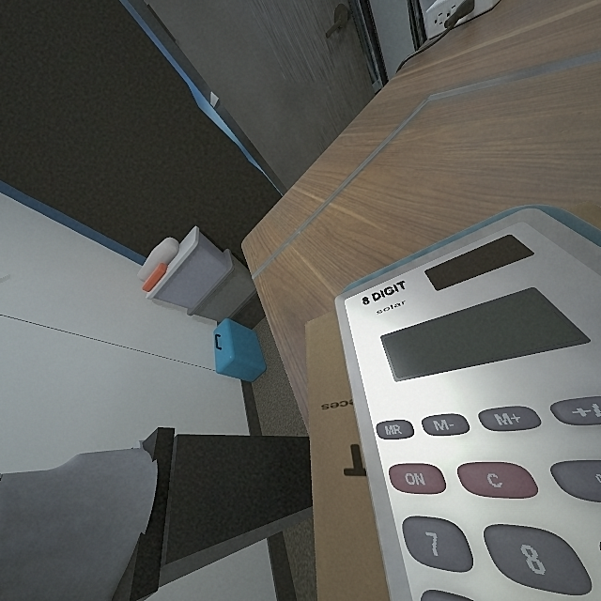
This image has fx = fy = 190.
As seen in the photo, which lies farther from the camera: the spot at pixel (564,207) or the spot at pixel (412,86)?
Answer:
the spot at pixel (412,86)
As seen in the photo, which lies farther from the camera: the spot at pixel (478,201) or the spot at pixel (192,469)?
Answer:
the spot at pixel (192,469)
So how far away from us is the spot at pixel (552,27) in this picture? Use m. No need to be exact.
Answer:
around 0.25 m
